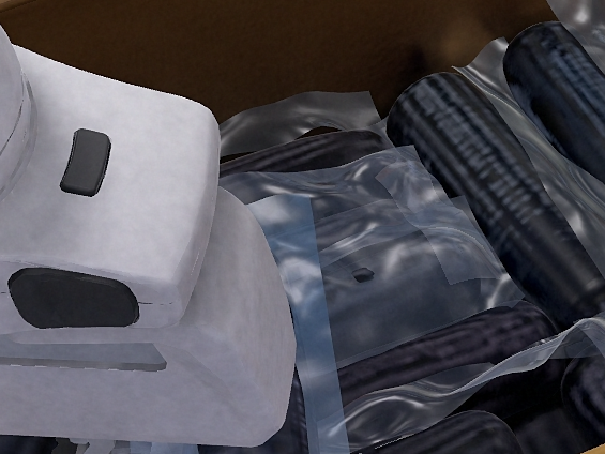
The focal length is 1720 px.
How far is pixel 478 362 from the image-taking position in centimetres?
67.4

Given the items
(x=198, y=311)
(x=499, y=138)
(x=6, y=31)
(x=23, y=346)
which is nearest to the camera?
(x=198, y=311)

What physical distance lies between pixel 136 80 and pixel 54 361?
26.1 centimetres

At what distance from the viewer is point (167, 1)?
701 mm

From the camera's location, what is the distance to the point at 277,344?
489 mm

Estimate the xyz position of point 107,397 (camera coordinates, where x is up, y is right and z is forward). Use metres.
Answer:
(-0.048, -0.055, 0.489)

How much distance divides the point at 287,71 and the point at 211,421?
0.293 m

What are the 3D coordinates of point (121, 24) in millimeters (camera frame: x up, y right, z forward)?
(82, -73, 700)

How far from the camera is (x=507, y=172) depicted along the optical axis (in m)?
0.721

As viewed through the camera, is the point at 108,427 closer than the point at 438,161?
Yes

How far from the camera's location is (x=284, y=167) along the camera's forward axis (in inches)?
29.19

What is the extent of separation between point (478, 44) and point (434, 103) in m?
0.055

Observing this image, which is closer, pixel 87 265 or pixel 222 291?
pixel 87 265

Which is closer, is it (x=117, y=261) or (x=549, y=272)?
(x=117, y=261)

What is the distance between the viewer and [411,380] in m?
0.667

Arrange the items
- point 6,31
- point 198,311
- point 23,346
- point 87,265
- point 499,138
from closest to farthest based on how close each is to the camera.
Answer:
point 87,265 < point 198,311 < point 23,346 < point 6,31 < point 499,138

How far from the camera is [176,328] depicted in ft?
1.466

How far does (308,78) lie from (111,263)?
35.3cm

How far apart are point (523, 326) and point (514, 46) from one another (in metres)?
0.149

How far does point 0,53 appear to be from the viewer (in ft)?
1.398

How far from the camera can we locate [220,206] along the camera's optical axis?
472mm

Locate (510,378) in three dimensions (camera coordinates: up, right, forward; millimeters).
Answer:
(-59, 82, 677)

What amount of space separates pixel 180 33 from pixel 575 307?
0.197 metres
